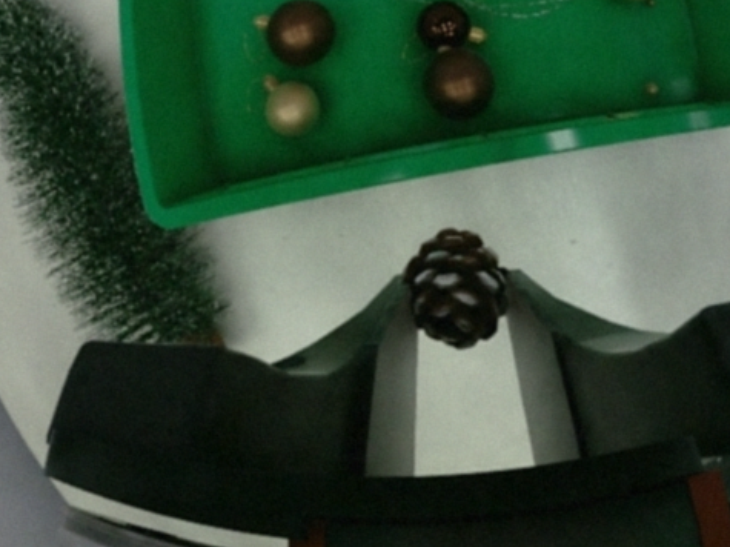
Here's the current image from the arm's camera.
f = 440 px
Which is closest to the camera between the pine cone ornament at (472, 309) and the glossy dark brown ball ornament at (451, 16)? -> pine cone ornament
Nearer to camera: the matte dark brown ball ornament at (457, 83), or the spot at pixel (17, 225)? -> matte dark brown ball ornament at (457, 83)
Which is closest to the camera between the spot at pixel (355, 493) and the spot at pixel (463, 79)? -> spot at pixel (355, 493)
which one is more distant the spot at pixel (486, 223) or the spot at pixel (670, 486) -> spot at pixel (486, 223)
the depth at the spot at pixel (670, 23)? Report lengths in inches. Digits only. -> 7.6
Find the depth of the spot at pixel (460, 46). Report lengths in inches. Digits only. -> 8.0
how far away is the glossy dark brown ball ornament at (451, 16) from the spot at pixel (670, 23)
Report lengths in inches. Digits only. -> 6.1
